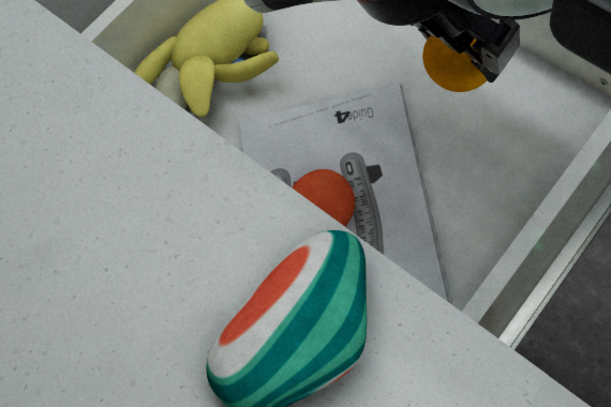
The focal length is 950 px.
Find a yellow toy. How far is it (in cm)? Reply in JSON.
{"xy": [220, 21], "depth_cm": 81.1}
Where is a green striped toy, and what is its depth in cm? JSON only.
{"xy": [291, 348], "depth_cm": 49.7}
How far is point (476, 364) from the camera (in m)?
0.527
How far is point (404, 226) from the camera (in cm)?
74.0
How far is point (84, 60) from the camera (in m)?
0.666
